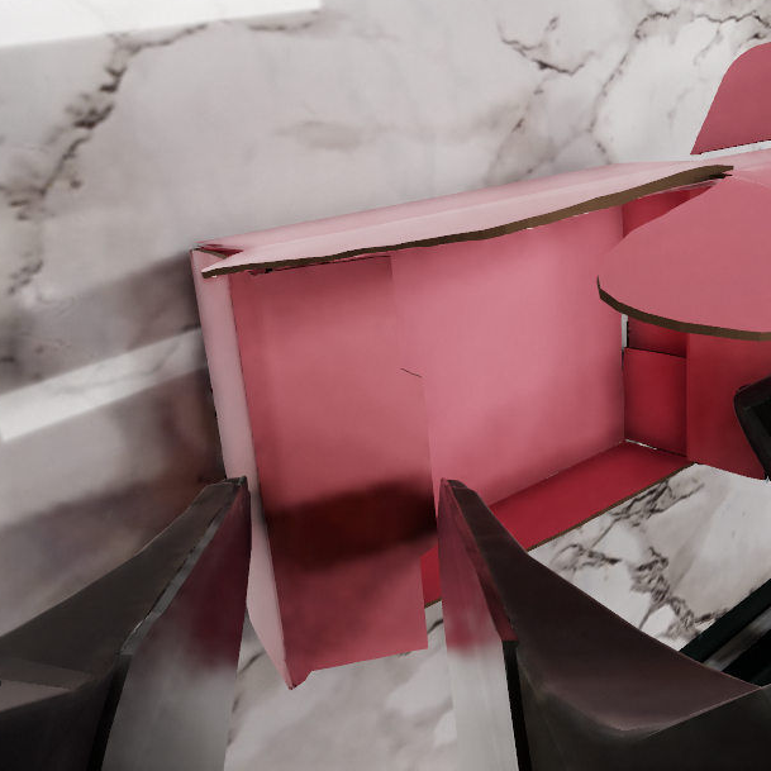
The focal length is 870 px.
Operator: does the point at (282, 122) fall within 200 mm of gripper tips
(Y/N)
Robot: Y
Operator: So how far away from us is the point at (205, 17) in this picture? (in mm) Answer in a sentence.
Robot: Along the camera's viewing axis, the point at (205, 17) is 154 mm out.
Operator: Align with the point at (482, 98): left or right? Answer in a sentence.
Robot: In the photo, the point at (482, 98) is found to the right of the gripper.
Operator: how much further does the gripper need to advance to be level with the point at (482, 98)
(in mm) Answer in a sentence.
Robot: In the gripper's forward direction, the gap from the tips to the point at (482, 98) measures 97 mm.
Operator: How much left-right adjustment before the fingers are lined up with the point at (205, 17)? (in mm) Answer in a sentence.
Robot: The side-to-side move that centers the gripper on the point at (205, 17) is 27 mm left.
